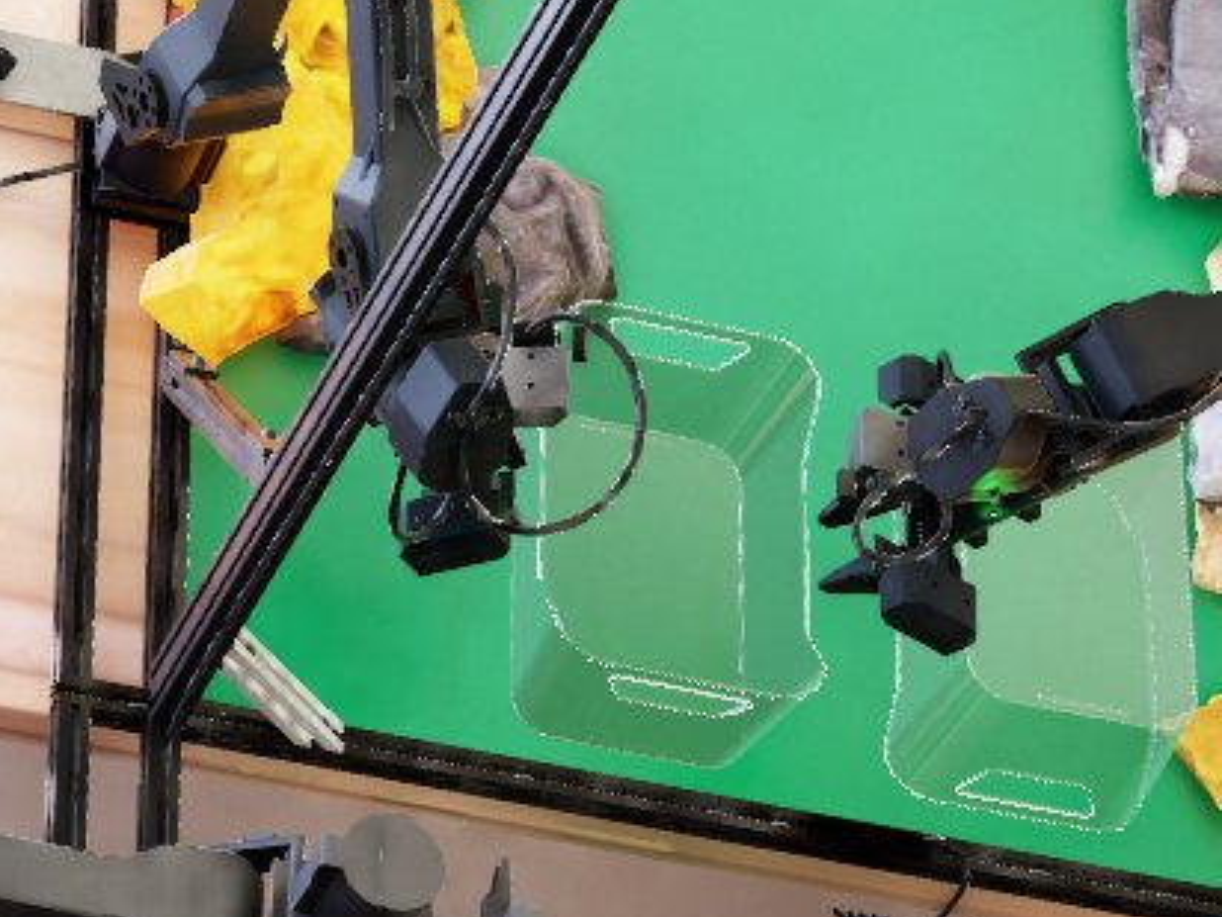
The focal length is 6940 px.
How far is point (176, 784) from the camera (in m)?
3.944
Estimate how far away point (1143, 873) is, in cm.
412.5
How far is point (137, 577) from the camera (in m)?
4.034
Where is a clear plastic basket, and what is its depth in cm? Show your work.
Location: (689, 556)
Edges: (667, 314), (667, 762)
Size in pixels = 762 - 314 = 448 px
Real size ≈ 27.0 cm
Distance from the camera = focal length * real size / size in pixels = 6940 * 27.0 / 448 = 418.3 cm
